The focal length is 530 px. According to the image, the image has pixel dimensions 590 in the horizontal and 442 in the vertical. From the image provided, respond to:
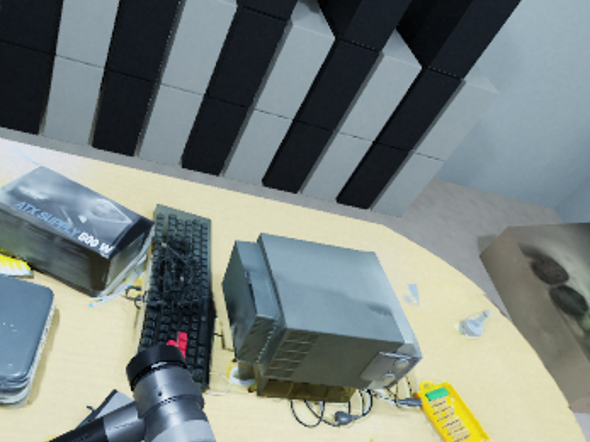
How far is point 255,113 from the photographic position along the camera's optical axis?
7.972 feet

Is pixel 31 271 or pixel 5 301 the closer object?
pixel 5 301

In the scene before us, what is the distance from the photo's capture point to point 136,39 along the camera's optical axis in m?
2.074

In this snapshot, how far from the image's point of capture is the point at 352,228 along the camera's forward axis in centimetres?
150.2

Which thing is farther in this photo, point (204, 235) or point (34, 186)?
point (204, 235)

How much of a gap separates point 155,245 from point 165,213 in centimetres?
11.7

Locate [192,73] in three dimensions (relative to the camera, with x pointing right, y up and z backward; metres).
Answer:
(-0.443, 0.628, -2.229)

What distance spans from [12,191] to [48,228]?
0.345 ft

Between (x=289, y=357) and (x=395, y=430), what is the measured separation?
0.327 metres

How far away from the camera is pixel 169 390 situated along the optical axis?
1.319ft

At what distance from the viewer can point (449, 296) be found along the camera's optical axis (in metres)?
1.472

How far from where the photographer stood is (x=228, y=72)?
2.257 metres

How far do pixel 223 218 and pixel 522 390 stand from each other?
0.820 meters

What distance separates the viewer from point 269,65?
92.00 inches

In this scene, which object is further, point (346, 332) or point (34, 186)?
point (34, 186)

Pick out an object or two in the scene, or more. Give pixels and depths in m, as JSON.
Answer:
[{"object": "black keyboard", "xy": [198, 317], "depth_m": 1.012}, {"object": "large grey box", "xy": [337, 344], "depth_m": 0.897}]

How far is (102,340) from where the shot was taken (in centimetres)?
91.8

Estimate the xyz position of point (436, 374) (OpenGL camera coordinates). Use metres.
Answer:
(0.309, -0.346, -1.239)
